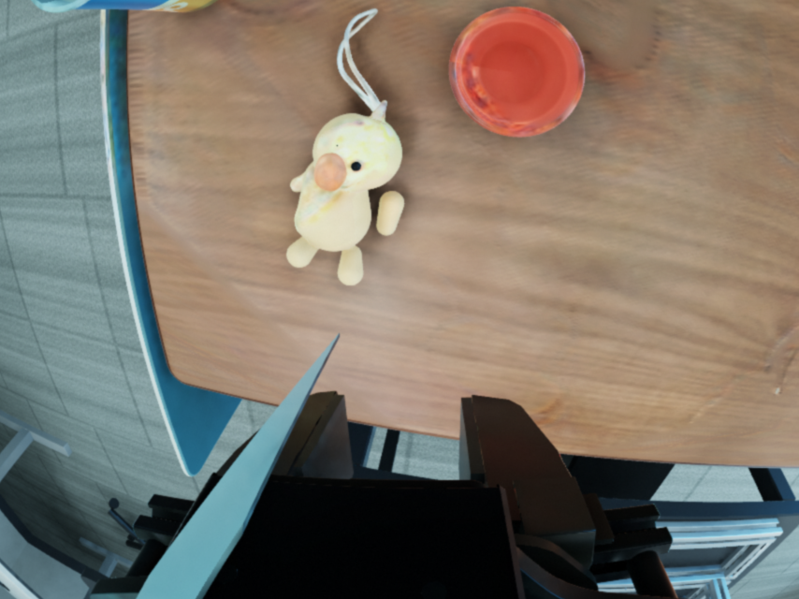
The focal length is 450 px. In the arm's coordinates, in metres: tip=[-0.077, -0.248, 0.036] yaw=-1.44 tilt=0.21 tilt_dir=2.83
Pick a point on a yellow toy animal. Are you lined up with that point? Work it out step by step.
Yellow toy animal: at (338, 212)
Going straight down, the gripper lands at: (440, 252)
Gap right in the image ~ -0.039 m
Gap up in the image ~ 0.027 m
Image right, in the arm's axes = (cos(yaw), sin(yaw)) = (cos(-1.44), sin(-1.44)) = (0.130, -0.991)
Image up, in the arm's axes = (-sin(yaw), cos(yaw)) = (0.991, 0.130)
Move = gap right * image right + gap up * image up = -0.039 * (0.130, -0.991) + 0.027 * (0.991, 0.130) = (0.022, 0.042) m
Goal = tip + move = (-0.077, -0.248) + (0.022, 0.042) = (-0.055, -0.206) m
Length of the move = sqrt(0.022**2 + 0.042**2) = 0.047 m
Lined up (within 0.02 m)? 0.047 >= 0.02, so no
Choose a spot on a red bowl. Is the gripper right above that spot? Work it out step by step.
Red bowl: at (544, 82)
Going straight down, the gripper lands at: (440, 252)
Gap right in the image ~ 0.041 m
Gap up in the image ~ 0.079 m
Image right, in the arm's axes = (cos(yaw), sin(yaw)) = (cos(-1.44), sin(-1.44)) = (0.130, -0.991)
Image up, in the arm's axes = (-sin(yaw), cos(yaw)) = (0.991, 0.130)
Move = gap right * image right + gap up * image up = 0.041 * (0.130, -0.991) + 0.079 * (0.991, 0.130) = (0.084, -0.030) m
Goal = tip + move = (-0.077, -0.248) + (0.084, -0.030) = (0.007, -0.278) m
Length of the move = sqrt(0.084**2 + (-0.030)**2) = 0.089 m
Lined up (within 0.02 m)? 0.089 >= 0.02, so no
